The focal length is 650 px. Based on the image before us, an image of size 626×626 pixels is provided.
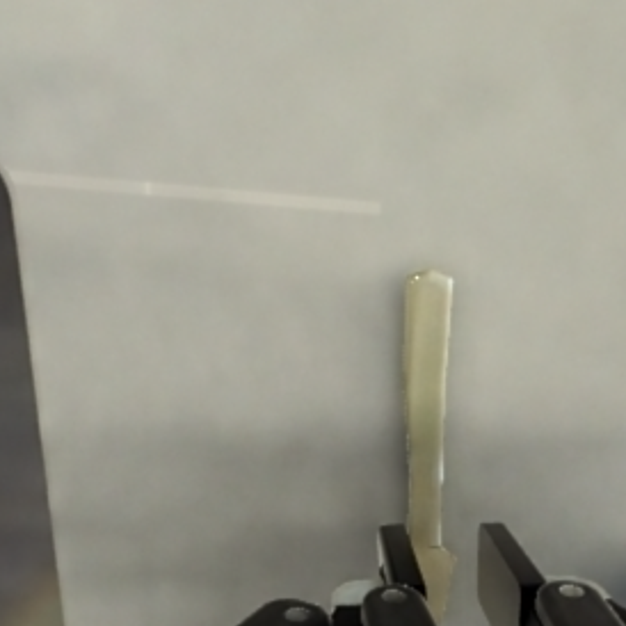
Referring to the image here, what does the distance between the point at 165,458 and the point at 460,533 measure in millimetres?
90

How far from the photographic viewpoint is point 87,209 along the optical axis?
164 millimetres

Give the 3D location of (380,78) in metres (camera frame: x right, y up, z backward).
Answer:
(0.015, 0.049, -0.156)

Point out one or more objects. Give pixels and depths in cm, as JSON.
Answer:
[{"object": "knife", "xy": [426, 293], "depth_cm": 16.5}]

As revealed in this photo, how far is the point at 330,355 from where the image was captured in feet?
0.57

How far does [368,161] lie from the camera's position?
0.16 metres

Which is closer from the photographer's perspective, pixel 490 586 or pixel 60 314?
pixel 490 586

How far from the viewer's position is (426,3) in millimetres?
153

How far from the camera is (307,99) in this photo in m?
0.16

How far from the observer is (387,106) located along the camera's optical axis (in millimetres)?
158

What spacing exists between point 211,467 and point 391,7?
0.12 metres

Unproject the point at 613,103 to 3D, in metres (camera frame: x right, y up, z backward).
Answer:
(0.068, 0.045, -0.158)

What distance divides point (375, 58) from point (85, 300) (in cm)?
8.9

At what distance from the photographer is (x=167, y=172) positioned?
0.16 meters

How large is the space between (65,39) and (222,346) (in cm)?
7.5

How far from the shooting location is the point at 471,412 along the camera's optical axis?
17.7cm
